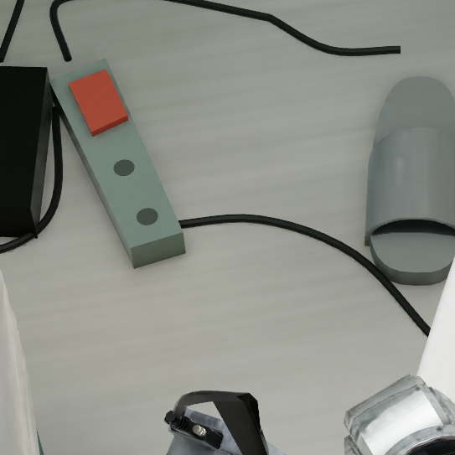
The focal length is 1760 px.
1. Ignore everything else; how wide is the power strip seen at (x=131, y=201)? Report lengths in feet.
0.2 ft
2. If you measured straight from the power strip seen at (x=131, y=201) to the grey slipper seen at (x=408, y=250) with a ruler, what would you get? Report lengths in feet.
0.9 ft
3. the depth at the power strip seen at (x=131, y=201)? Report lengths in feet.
5.9 ft
